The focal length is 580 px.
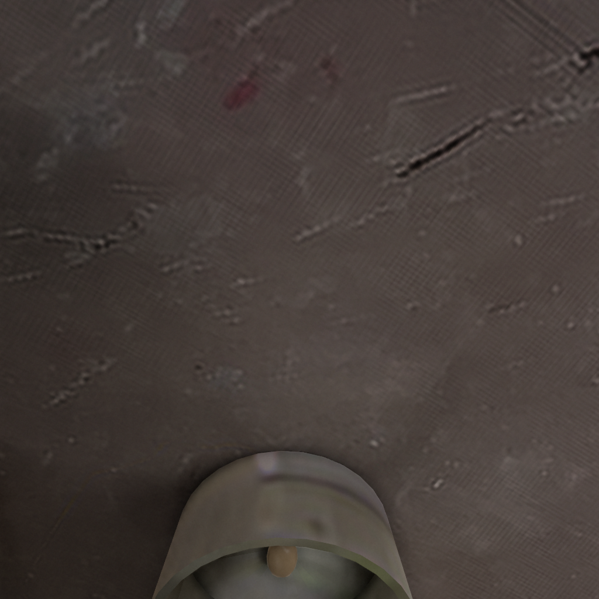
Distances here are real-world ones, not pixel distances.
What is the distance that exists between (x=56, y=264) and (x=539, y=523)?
0.103 m

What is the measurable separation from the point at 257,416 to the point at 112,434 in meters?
0.027

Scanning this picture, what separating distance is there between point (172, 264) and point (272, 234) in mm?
17

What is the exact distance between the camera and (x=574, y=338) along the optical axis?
0.332ft

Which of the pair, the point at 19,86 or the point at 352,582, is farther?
the point at 352,582

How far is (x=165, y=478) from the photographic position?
110 mm

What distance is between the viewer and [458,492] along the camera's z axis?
11.2 centimetres

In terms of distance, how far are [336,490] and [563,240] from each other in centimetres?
5.7

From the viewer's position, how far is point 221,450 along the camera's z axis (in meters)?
0.108

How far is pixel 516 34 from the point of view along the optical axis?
8.4 centimetres

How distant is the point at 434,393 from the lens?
10.5 centimetres

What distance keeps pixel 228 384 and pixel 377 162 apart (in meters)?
0.046

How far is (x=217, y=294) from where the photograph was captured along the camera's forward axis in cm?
9.8

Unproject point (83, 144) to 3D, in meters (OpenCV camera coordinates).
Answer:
(-0.033, -0.024, 0.089)

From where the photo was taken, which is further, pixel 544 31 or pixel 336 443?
pixel 336 443

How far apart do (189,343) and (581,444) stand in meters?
0.075

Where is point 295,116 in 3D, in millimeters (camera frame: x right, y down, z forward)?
(-1, -28, 88)

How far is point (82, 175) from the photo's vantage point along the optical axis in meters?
0.090

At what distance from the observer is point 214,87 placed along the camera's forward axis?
8.6 centimetres

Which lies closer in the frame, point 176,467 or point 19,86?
point 19,86

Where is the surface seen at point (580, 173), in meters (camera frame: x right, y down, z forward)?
(0.044, -0.020, 0.091)
